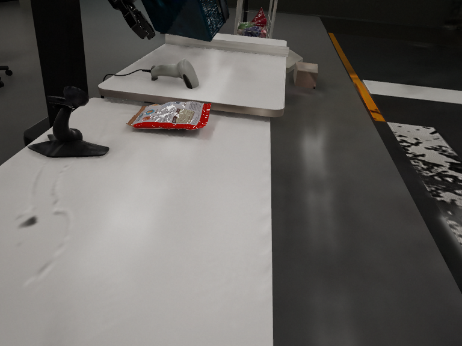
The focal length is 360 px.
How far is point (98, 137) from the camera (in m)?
0.934
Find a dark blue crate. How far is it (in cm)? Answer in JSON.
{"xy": [190, 14], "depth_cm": 139.6}
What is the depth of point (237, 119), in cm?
111.8
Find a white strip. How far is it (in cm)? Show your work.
Position in the image: (232, 46)
Opposite edges: (165, 39), (288, 52)
Size in pixels = √((288 - 165)² + (52 - 39)²) = 124 px
True size ≈ 60.4 cm
Depth = focal length × true size / size in pixels = 360 × 60.4 / 124 = 175.4 cm
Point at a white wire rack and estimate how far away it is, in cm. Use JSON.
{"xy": [269, 37], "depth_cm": 258.6}
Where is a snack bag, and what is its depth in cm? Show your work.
Position in the image: (187, 119)
Opposite edges: (133, 115), (208, 115)
Size in pixels = 208 - 133 = 75 px
True size ≈ 21.7 cm
Depth = focal length × true size / size in pixels = 360 × 21.7 / 75 = 104.2 cm
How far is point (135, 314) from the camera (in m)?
0.487
